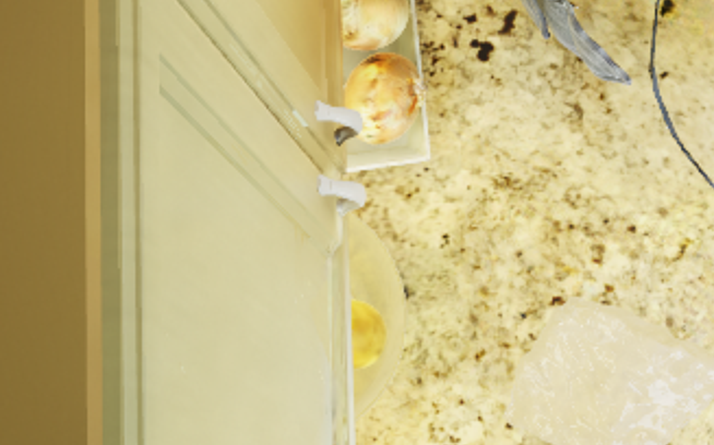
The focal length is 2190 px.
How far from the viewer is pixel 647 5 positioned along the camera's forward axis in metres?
2.326

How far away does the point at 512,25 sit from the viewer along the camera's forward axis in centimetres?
234.5

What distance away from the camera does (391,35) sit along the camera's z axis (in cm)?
229.8

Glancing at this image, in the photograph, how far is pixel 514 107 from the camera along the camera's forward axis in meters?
2.328

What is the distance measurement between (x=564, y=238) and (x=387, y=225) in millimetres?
188

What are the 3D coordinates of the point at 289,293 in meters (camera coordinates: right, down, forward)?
(-0.048, 0.050, 1.575)

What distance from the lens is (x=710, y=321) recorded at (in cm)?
225.5

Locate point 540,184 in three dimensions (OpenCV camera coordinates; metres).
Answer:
(0.193, -0.040, 2.309)

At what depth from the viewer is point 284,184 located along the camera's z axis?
5.009 ft

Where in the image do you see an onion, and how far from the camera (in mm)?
[383,77], 2257 mm

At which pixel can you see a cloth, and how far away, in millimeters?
(568, 33), 2181 millimeters

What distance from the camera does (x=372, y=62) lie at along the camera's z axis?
227.2 cm

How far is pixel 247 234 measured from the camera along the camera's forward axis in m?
1.439
